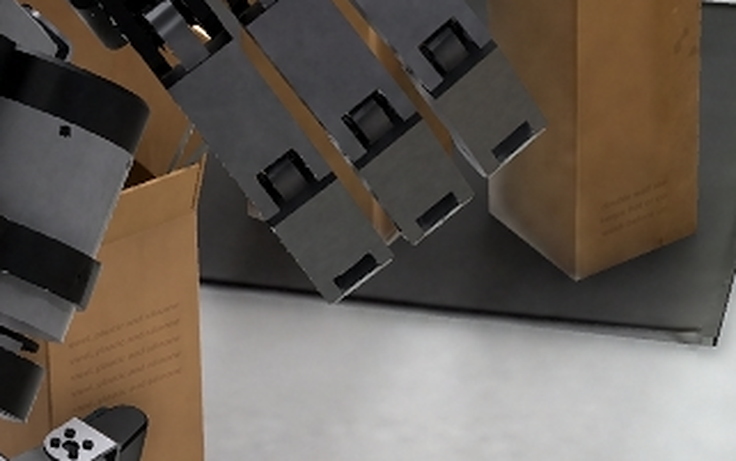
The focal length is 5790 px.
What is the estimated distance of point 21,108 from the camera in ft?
5.76

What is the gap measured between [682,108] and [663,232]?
5.8 centimetres

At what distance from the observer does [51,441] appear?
201.1 centimetres

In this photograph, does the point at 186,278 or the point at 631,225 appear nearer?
the point at 186,278

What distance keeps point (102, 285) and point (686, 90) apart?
0.40m

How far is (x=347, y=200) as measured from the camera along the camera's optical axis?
72.50 inches

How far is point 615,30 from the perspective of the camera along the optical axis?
2.30 metres

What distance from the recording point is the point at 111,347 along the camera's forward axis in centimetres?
204.0

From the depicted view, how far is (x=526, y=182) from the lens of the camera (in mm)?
2364

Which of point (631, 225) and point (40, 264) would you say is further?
point (631, 225)

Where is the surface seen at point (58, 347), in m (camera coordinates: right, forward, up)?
(-0.108, 2.026, -0.041)

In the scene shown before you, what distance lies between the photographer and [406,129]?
183.2 cm

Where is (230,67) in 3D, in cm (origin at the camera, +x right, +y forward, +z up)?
(-4.3, 180.5, 5.1)

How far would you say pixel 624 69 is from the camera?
7.597 ft

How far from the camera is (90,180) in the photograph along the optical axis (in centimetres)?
176.6

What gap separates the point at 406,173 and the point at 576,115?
47.0cm

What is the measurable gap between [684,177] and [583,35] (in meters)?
0.10

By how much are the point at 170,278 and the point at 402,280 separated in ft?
1.07

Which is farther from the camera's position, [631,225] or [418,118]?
[631,225]

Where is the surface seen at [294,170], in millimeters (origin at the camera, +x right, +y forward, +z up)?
(-23, 1824, 19)

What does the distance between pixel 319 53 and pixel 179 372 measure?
0.28 metres

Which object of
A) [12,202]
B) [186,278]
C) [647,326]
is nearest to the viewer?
[12,202]

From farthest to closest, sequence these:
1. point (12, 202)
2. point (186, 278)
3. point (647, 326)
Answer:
1. point (647, 326)
2. point (186, 278)
3. point (12, 202)
